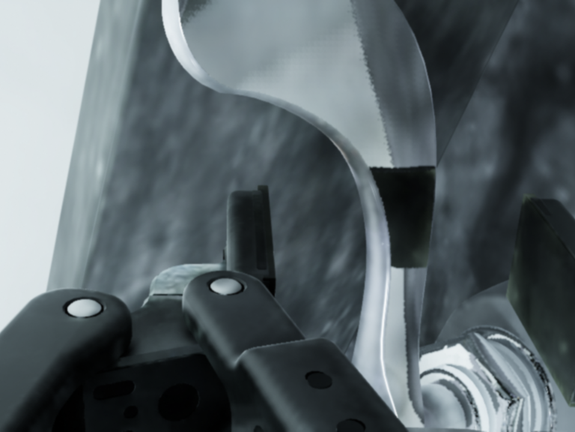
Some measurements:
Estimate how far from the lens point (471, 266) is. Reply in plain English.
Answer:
Point (471, 266) lies at roughly 0.240 metres from the camera.
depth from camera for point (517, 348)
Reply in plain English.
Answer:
The estimated depth of point (517, 348) from the camera is 0.196 metres.
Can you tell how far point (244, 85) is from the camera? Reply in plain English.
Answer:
Point (244, 85) lies at roughly 0.139 metres from the camera.
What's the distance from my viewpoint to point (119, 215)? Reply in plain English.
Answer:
The distance from the camera to point (119, 215) comes out to 0.192 metres.
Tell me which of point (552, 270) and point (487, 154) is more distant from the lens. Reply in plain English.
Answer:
Between point (552, 270) and point (487, 154), the greater distance from the camera belongs to point (487, 154).
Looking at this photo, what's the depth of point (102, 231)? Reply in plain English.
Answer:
From the viewpoint of this photo, point (102, 231) is 0.193 metres away.
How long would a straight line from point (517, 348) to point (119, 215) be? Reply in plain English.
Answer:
The distance of point (517, 348) from point (119, 215) is about 0.091 metres.
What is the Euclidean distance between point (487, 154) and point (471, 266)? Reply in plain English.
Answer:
Point (487, 154) and point (471, 266) are 0.031 metres apart.
